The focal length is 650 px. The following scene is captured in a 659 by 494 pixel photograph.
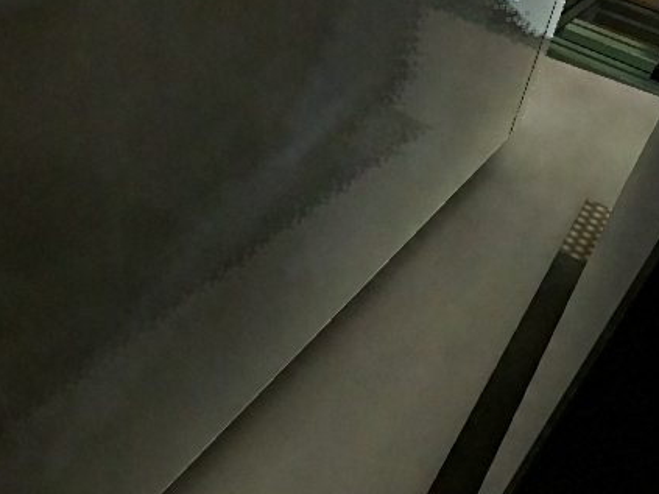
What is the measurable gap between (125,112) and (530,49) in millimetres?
299

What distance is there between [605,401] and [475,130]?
27.7 centimetres

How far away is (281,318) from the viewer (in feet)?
0.821

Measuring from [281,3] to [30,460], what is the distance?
0.416ft

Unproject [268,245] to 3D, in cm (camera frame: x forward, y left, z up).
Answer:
(21.2, 2.0, 0.1)

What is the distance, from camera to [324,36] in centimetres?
17.9

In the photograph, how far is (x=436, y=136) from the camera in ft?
0.993

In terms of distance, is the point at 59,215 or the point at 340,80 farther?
the point at 340,80

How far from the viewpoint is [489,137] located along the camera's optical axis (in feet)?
1.275

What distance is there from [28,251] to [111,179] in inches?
0.86

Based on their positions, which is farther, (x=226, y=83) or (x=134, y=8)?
(x=226, y=83)

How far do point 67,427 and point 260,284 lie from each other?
0.252ft

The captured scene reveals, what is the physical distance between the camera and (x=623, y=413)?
9.4 centimetres

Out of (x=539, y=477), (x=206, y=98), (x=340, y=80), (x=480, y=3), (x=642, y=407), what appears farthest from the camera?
(x=480, y=3)

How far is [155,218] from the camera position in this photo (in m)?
0.155

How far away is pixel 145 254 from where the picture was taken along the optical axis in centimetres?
15.9

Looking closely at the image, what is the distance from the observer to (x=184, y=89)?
14.2 centimetres

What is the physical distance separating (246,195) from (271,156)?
0.013m

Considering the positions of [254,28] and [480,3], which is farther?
[480,3]

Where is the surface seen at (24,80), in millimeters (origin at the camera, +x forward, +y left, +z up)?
(108, 51, 28)

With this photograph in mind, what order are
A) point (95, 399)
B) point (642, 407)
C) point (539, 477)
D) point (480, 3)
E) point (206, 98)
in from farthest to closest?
point (480, 3) > point (95, 399) > point (206, 98) > point (539, 477) > point (642, 407)

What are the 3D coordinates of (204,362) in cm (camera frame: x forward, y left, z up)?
(21.4, 4.1, -3.8)

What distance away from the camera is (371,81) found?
217 millimetres
